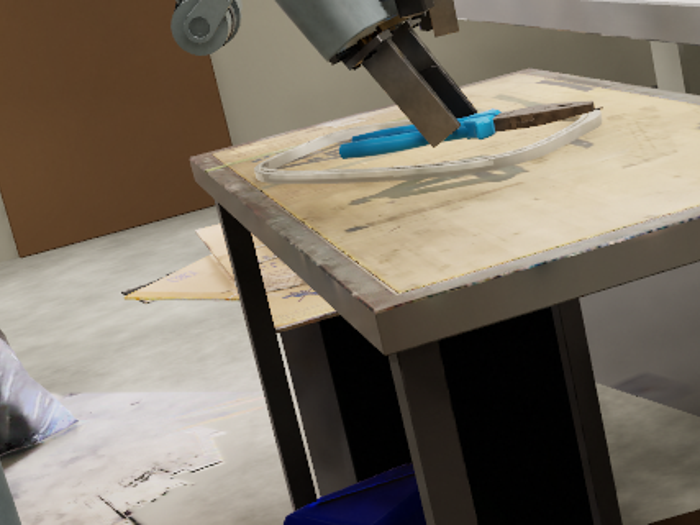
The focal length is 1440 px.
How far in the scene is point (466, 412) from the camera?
2.153m

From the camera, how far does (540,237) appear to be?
1.011 metres

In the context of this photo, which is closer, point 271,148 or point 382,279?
point 382,279

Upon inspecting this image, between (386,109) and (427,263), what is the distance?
762mm

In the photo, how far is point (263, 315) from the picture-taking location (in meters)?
1.734

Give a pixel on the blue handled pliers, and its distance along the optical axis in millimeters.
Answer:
[482, 120], 1143 millimeters

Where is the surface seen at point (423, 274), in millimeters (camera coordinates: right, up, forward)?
(50, -8, 984)

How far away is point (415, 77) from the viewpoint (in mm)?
1142

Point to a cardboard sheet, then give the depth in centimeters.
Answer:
(202, 284), 216.8 centimeters

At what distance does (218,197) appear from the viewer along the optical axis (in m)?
1.556

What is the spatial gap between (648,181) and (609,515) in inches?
35.60

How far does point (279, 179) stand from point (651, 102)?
0.373 metres

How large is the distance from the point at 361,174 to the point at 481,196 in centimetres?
19.0

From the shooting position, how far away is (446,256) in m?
1.016

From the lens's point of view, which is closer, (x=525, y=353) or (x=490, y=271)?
(x=490, y=271)

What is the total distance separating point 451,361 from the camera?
213.2 centimetres

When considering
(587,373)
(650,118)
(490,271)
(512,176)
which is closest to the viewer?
(490,271)

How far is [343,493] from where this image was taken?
1.804m

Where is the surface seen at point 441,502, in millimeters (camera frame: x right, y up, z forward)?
(63, -165, 992)
